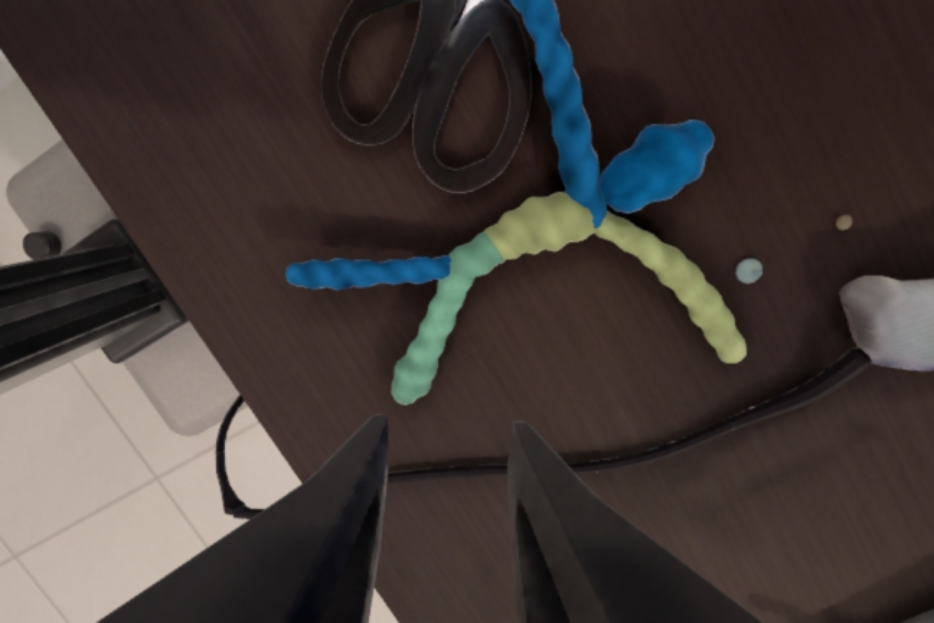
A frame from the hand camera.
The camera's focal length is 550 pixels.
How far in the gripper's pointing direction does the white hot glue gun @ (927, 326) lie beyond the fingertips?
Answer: ~2.4 inches
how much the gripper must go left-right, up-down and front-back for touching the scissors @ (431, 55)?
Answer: 0.3 inches to the left, 2.7 inches up, 3.8 inches forward
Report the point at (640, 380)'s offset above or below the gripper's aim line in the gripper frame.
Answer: 1.4 inches down
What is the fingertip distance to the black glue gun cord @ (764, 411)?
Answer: ~5.2 inches
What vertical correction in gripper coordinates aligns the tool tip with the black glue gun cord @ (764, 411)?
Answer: 1.6 inches down
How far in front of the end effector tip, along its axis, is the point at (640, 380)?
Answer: ~3.0 inches
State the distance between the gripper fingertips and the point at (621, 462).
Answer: ~4.3 inches
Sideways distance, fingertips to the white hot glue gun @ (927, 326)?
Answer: 5.4 inches to the right
